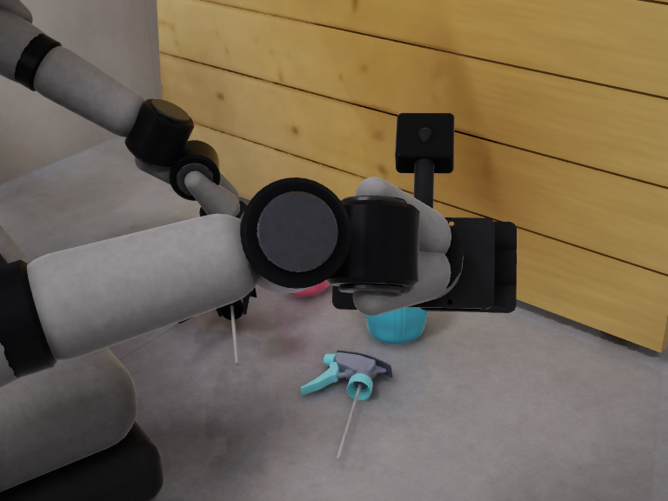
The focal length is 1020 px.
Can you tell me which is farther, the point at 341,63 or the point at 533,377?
the point at 341,63

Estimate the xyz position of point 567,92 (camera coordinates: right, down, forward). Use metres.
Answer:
(0.270, -0.183, 1.179)

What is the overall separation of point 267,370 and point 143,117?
0.335 meters

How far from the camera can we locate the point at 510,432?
110.9 cm

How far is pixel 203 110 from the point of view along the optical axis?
1.624 m

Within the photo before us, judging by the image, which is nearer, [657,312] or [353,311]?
[657,312]

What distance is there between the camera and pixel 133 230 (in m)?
1.581

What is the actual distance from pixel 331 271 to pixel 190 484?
21.54 inches

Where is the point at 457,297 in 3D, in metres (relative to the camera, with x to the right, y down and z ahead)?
(0.088, 0.034, 0.728)

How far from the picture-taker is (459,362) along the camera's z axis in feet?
4.039

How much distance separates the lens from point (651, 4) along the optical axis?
1.080 meters

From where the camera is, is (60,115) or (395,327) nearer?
(395,327)

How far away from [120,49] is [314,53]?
1.960ft

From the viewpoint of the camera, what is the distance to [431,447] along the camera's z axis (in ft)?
3.584

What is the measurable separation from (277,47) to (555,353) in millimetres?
594

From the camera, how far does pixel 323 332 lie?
1.301 meters

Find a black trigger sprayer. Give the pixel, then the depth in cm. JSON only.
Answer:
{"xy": [229, 310], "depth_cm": 129.7}

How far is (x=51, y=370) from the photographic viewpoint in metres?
0.890
